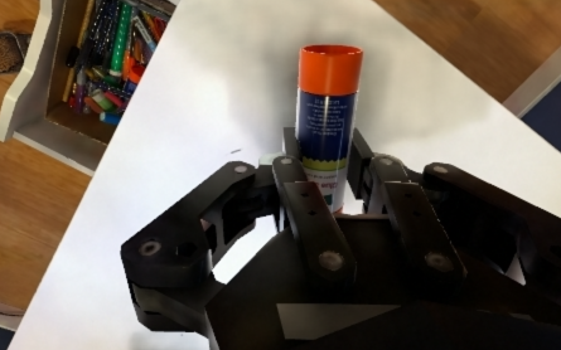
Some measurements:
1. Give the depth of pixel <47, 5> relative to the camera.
Pixel <47, 5> sits about 0.373 m away.
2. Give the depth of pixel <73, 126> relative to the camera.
Pixel <73, 126> sits about 0.484 m away.
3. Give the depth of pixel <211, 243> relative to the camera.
Pixel <211, 243> sits about 0.112 m away.
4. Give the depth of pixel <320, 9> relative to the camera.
Pixel <320, 9> sits about 0.146 m away.
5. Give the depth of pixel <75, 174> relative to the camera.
Pixel <75, 174> sits about 1.016 m away.
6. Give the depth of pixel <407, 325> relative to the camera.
Pixel <407, 325> sits about 0.044 m away.
